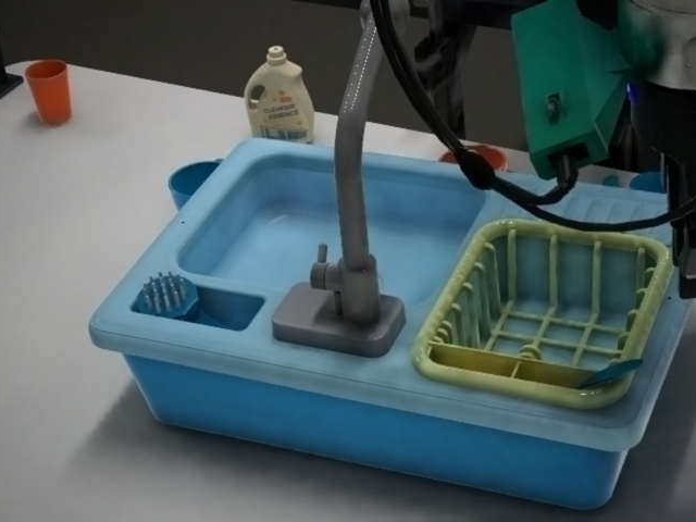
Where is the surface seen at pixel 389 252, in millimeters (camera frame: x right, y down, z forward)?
(33, -6, 1191)

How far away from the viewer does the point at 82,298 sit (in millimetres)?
1250

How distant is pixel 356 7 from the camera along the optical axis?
56.98 inches

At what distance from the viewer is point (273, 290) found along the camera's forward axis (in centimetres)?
106.5

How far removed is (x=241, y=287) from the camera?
3.514 feet

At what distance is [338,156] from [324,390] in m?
0.159

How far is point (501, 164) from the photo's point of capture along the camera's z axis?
4.257 feet

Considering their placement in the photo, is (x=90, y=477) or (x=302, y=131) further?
(x=302, y=131)

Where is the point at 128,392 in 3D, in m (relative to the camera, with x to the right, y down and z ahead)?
(-0.164, 0.098, 1.144)

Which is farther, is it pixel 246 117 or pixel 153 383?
pixel 246 117

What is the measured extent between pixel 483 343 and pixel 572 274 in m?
0.082

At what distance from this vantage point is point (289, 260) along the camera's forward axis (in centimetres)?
119.5

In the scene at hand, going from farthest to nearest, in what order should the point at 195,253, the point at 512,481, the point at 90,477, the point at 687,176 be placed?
the point at 195,253 > the point at 90,477 > the point at 512,481 > the point at 687,176

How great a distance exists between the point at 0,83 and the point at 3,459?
0.580 meters

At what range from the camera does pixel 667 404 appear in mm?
1080

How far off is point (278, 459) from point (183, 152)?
0.447 meters

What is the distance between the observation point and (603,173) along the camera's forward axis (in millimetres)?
1337
